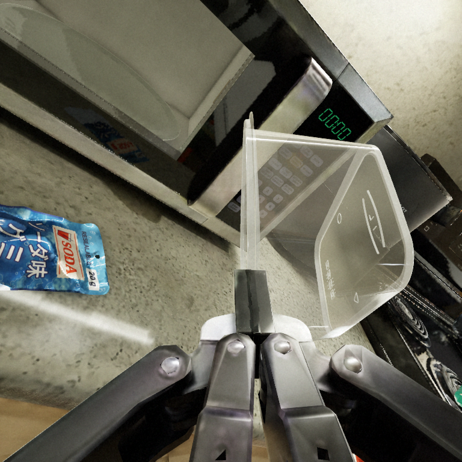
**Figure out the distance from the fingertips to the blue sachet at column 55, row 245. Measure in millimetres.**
approx 196 millimetres

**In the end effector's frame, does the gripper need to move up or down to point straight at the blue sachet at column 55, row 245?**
down

